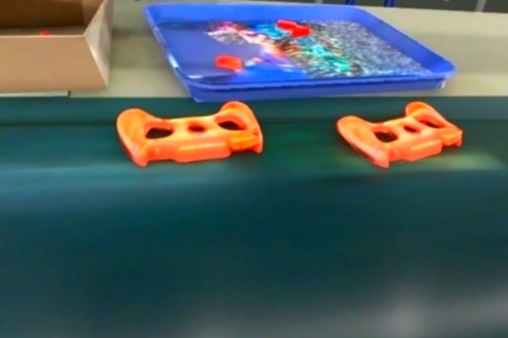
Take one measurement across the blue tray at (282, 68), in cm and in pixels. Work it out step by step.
Physical size ≈ 41.0 cm
Edges: (164, 52), (435, 52)
Size in pixels = 435 - 164 = 271 px
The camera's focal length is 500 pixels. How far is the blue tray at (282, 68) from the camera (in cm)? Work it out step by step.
Depth = focal length · physical size / size in pixels = 500 · 41.0 / 271 = 75.6 cm
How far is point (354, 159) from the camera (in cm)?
53.0
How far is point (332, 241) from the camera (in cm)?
41.5
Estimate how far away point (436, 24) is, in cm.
102.8
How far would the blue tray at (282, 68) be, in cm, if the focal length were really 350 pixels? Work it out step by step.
Depth = focal length · physical size / size in pixels = 350 · 41.0 / 271 = 53.0 cm
